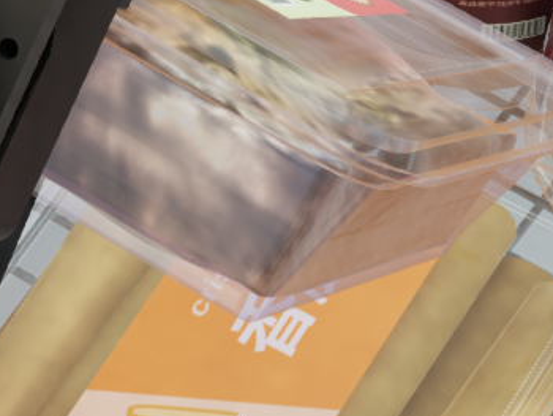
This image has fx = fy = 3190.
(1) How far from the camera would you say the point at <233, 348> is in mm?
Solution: 990 mm
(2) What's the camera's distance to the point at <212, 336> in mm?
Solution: 993 mm
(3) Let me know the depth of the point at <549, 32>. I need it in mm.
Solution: 1037 mm
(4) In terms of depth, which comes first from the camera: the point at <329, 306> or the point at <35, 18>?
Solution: The point at <35, 18>
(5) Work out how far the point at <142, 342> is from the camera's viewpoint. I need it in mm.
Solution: 992 mm
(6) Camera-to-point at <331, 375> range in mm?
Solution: 985 mm
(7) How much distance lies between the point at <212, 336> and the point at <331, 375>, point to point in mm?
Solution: 39 mm
